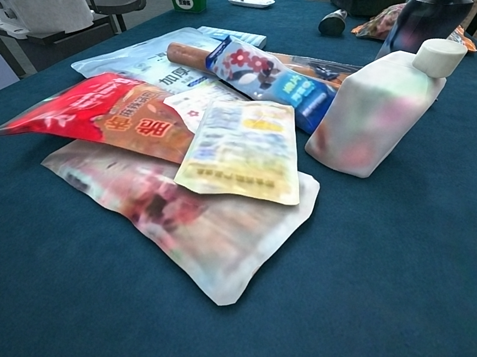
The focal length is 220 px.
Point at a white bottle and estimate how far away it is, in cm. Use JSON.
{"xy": [351, 132], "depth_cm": 18.3}
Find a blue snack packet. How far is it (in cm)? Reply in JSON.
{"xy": [260, 70], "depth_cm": 26.3}
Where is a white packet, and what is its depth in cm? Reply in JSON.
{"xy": [190, 113], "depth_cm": 23.8}
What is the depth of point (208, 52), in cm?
30.4
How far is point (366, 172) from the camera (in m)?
0.197
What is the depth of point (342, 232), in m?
0.169
